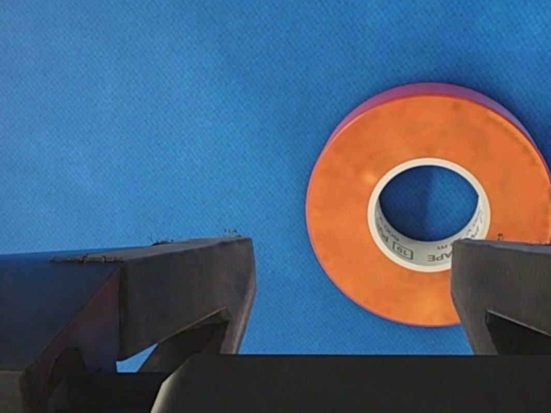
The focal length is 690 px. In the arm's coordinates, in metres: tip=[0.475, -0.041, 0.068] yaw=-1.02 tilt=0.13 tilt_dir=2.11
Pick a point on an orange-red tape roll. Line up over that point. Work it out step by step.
Orange-red tape roll: pixel (428, 115)
Going straight down, the gripper lands at: (372, 177)
Error right in the picture: about 0.016 m
Error up in the picture: about 0.020 m
Picture right, in the arm's axes = (cos(yaw), sin(yaw)) = (cos(-1.02), sin(-1.02)) = (0.523, -0.852)
Picture up, in the arm's axes = (-sin(yaw), cos(yaw)) = (0.852, 0.523)
Move = error right * picture right + error up * picture up = 0.016 * (0.523, -0.852) + 0.020 * (0.852, 0.523) = (0.025, -0.003) m
New position = tip + move = (0.475, -0.041) + (0.025, -0.003) = (0.500, -0.044) m
Distance to move = sqrt(0.025^2 + (-0.003)^2) = 0.025 m
Already lined up (within 0.02 m)? 0.025 >= 0.02, so no
